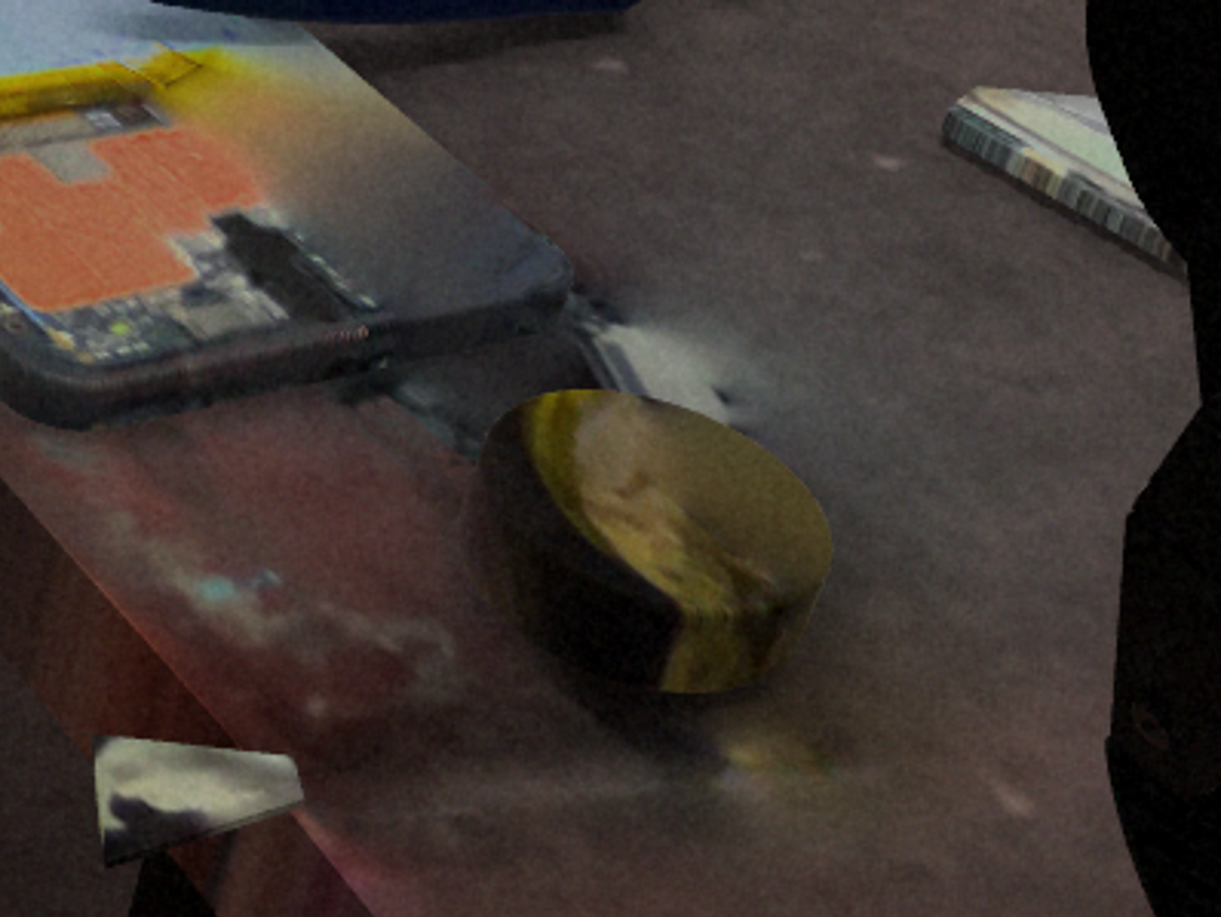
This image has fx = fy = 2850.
Prompt: Is the yellow tin more than 20 mm in width? Write 1 for yes and 0 for no.
Response: 1

